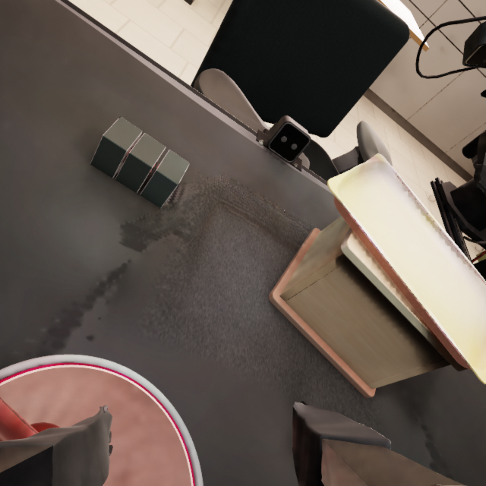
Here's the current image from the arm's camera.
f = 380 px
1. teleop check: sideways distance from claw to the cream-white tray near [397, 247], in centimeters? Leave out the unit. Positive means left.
-15.1
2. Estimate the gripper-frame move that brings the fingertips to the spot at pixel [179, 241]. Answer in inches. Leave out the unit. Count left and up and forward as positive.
1.9, 2.6, 9.8
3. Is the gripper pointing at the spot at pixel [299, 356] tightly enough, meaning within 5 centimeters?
no
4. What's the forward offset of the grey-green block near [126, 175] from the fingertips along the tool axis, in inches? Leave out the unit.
9.1
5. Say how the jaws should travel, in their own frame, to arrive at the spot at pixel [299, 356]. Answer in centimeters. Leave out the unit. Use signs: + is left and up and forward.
-6.4, -4.2, 26.4
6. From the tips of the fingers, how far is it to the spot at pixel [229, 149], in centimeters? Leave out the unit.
41.3
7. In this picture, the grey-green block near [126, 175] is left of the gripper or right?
left
